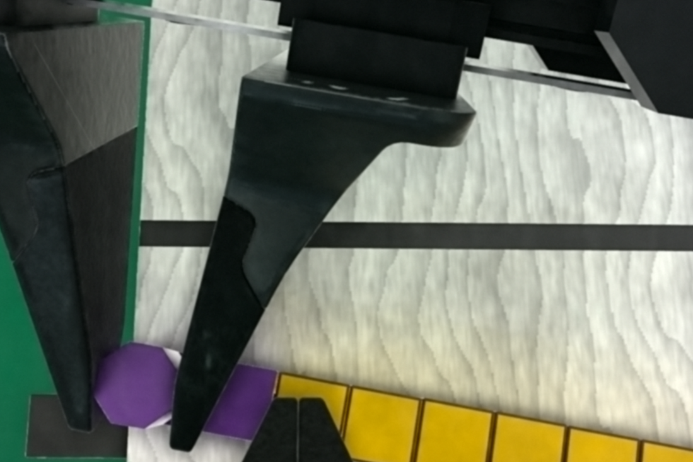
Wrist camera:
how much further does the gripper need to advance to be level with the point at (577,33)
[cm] 2.2 centimeters
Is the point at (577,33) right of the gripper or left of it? right
